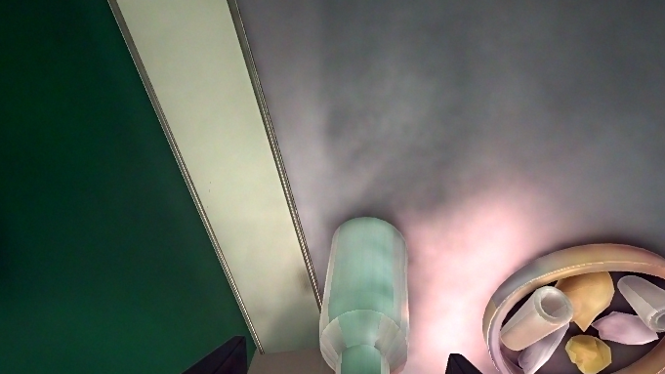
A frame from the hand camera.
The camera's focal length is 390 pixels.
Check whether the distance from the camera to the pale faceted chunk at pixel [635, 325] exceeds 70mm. Yes
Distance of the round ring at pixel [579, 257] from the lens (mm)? 151
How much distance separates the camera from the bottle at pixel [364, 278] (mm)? 116
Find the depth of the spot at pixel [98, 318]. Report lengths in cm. 19.9
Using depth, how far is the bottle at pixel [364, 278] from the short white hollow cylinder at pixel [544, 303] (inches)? 3.5
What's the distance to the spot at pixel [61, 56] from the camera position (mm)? 150
